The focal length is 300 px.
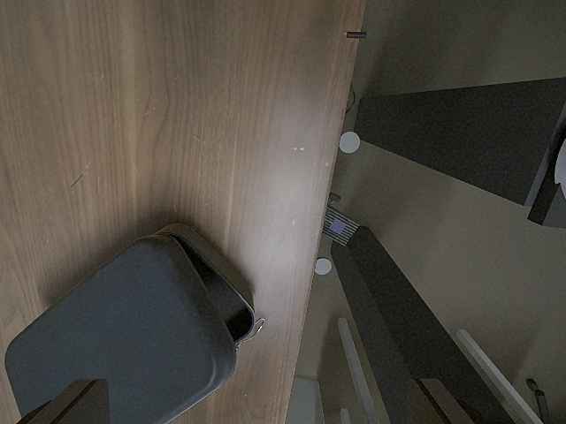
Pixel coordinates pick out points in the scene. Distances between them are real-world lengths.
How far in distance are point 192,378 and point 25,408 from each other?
195 mm

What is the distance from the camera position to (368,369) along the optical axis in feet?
5.107

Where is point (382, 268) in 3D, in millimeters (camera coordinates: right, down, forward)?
(308, 177, 944)

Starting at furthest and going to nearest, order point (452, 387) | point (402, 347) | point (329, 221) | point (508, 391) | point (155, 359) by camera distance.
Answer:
point (508, 391)
point (329, 221)
point (402, 347)
point (452, 387)
point (155, 359)

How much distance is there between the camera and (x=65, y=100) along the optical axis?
0.307m

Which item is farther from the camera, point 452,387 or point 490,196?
point 490,196

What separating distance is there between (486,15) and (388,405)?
1.250 metres

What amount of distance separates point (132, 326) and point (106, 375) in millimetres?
52

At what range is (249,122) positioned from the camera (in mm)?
317

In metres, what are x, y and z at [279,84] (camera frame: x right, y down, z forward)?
(-0.004, -0.128, 0.305)

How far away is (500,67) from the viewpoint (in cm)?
110.0

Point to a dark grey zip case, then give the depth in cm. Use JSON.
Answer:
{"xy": [133, 307], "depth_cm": 27.3}

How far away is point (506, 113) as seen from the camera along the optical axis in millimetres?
397

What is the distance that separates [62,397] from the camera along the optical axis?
0.247 ft

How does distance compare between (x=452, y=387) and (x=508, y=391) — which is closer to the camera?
(x=452, y=387)

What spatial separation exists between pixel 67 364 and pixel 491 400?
2.101 ft

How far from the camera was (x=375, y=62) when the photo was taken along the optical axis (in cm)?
108.8

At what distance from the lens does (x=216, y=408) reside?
0.449 m
